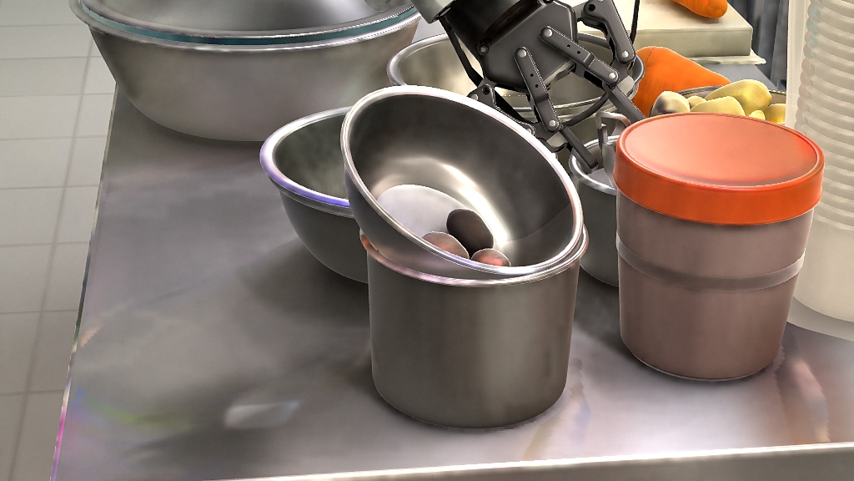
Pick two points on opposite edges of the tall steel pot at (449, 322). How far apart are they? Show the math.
Actual span ~ 13.6 cm
Edges: (370, 330), (572, 325)
Span in pixels = sqrt((572 - 370)**2 + (330 - 325)**2) = 202 px
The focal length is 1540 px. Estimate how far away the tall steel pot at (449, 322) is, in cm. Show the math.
Depth = focal length * actual span / span in pixels = 1540 * 13.6 / 202 = 103.7 cm
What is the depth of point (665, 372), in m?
1.094
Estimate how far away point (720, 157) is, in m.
1.055
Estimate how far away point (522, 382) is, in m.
1.013
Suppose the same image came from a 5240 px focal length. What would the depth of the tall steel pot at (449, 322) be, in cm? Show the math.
Depth = focal length * actual span / span in pixels = 5240 * 13.6 / 202 = 352.8 cm
